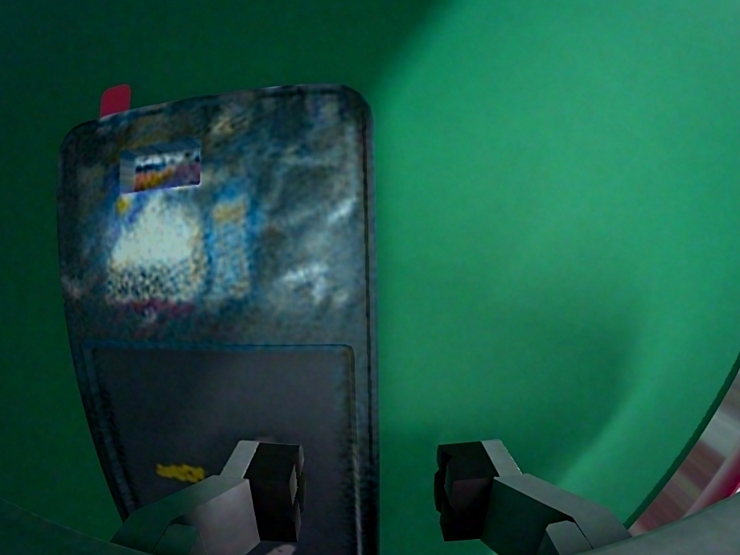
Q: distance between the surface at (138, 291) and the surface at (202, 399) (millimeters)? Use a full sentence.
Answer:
The direct distance between the surface at (138, 291) and the surface at (202, 399) works out to 32 mm.
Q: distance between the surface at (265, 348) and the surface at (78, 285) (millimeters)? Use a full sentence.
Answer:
The direct distance between the surface at (265, 348) and the surface at (78, 285) works out to 55 mm.
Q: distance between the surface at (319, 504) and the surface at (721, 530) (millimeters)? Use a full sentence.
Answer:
The direct distance between the surface at (319, 504) and the surface at (721, 530) works out to 95 mm.
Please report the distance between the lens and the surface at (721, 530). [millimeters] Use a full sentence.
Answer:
The camera sees the surface at (721, 530) at a depth of 29 mm.
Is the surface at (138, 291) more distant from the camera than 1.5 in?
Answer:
yes
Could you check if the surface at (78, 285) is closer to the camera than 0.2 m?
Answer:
yes
